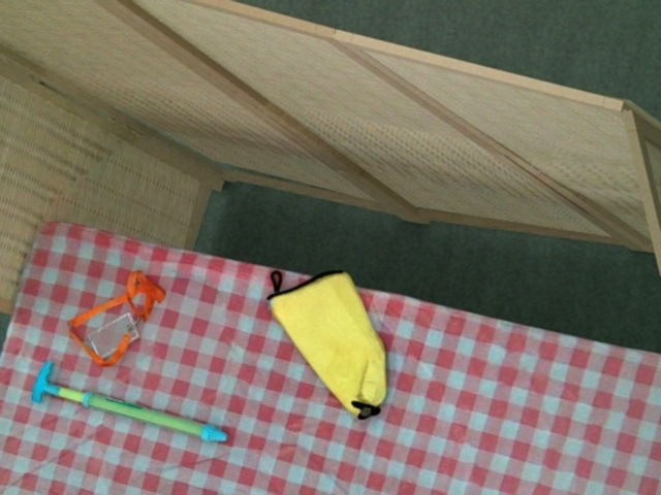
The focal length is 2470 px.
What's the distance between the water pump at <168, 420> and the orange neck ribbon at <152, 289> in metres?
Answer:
I'd say 0.26 m.
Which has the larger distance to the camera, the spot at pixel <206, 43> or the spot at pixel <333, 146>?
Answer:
The spot at pixel <333, 146>, by depth.
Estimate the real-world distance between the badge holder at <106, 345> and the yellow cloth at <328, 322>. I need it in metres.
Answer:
I get 0.46 m.
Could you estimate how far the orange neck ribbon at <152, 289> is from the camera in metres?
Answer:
Looks like 4.66 m.
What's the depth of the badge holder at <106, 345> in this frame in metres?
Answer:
Looks like 4.68 m.
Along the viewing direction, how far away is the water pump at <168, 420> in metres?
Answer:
4.57 m from the camera.
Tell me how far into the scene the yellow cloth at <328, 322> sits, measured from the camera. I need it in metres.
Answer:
Roughly 4.50 m.
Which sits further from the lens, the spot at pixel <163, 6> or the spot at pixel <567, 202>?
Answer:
The spot at pixel <567, 202> is the more distant one.
